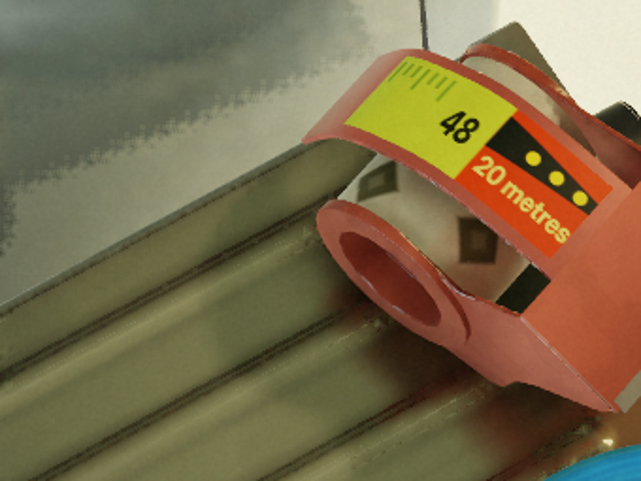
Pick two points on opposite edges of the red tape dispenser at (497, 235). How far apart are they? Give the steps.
Physical size ≈ 7.0 cm
Edge pixels: (414, 332), (599, 119)
Size in the image = sqrt((599 - 414)^2 + (332 - 119)^2) = 282 px
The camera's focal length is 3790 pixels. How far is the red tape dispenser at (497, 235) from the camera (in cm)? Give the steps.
Depth = focal length * physical size / size in the image = 3790 * 7.0 / 282 = 94.1 cm
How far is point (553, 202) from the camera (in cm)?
87.7
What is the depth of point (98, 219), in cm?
111.7
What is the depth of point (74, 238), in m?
1.120
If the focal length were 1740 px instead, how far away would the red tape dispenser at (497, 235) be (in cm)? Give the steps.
Depth = focal length * physical size / size in the image = 1740 * 7.0 / 282 = 43.2 cm
